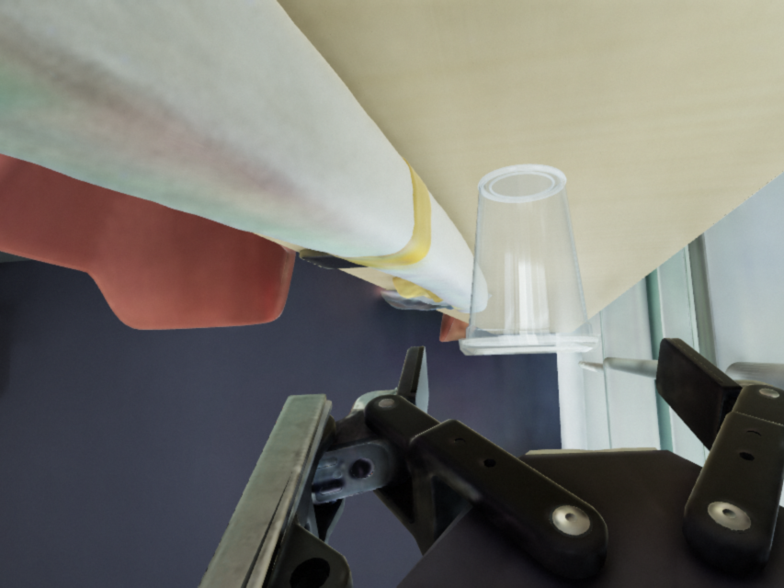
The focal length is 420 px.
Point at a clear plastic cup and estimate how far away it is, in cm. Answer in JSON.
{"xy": [514, 215], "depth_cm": 27.3}
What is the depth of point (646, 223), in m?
0.415
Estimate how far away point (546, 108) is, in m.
0.218
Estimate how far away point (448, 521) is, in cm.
9.5
